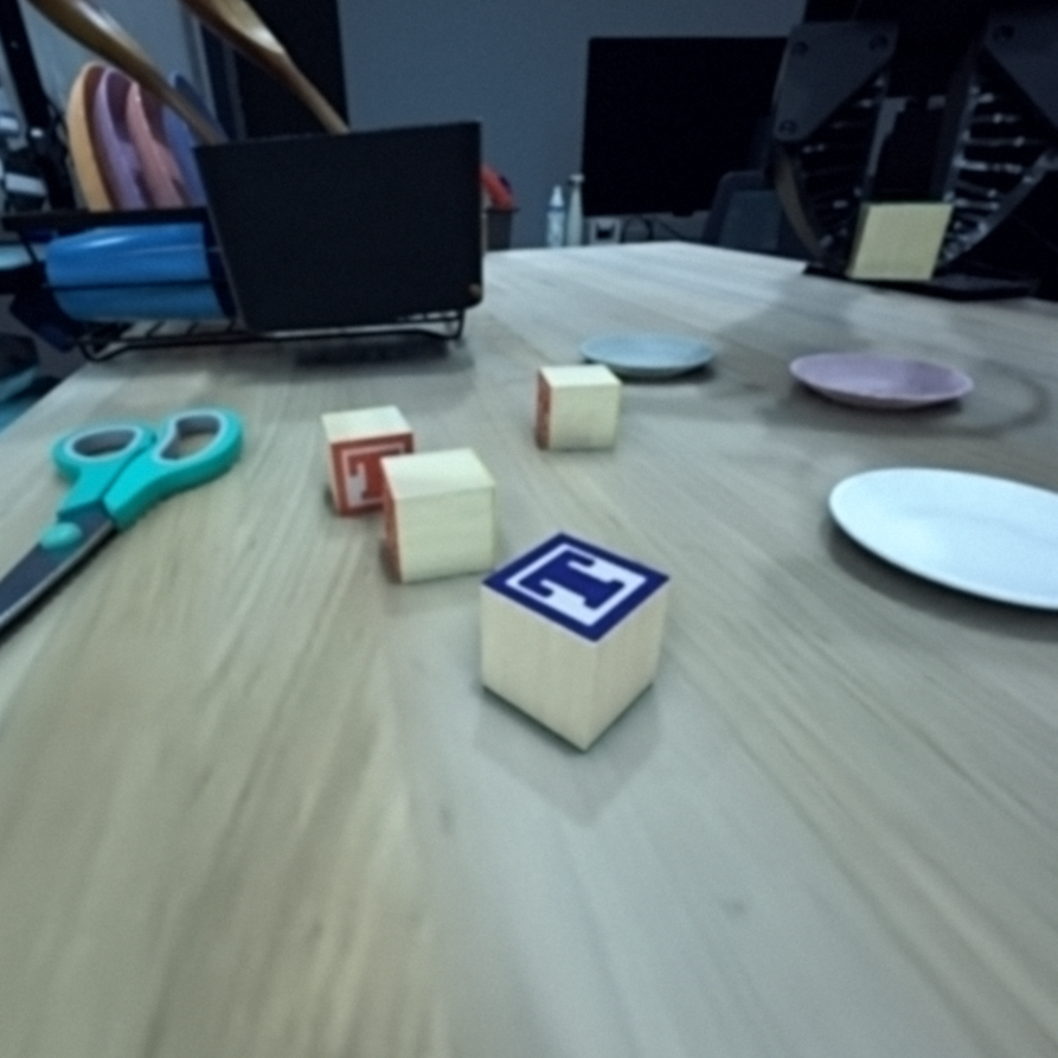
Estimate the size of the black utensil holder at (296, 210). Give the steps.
True span ≈ 14.6 cm
Opposite edges: (217, 239), (483, 215)
Apparent span = √((483 - 217)² + (239 - 215)²) = 267 px
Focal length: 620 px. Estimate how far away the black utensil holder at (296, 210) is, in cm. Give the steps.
Depth = focal length · true span / apparent span = 620 · 14.6 / 267 = 33.9 cm
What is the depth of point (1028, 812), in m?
0.12
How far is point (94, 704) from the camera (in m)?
0.15
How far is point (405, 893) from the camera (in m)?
0.11
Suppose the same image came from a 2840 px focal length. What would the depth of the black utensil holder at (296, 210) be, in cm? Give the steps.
Depth = focal length · true span / apparent span = 2840 · 14.6 / 267 = 155.3 cm
